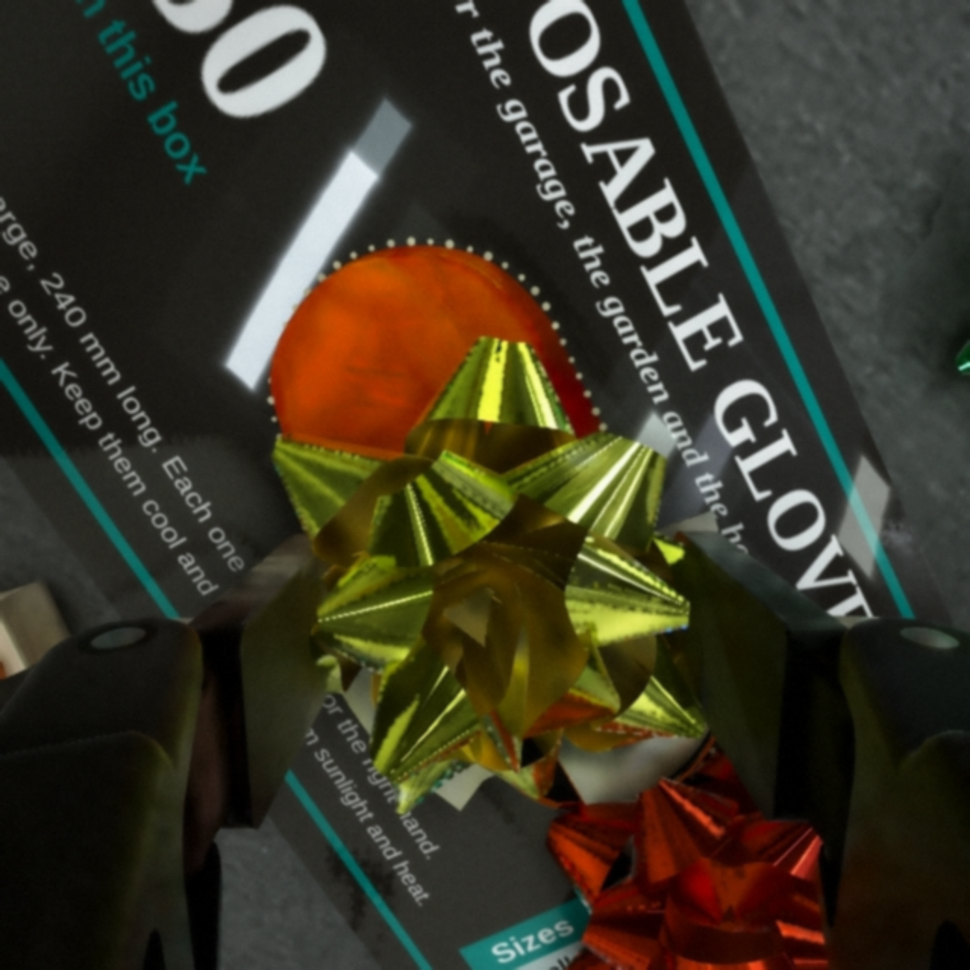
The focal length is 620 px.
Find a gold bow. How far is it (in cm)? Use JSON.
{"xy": [547, 597], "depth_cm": 8.5}
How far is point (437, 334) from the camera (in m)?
0.097
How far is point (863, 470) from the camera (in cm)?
10.8
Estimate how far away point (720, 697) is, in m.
0.076
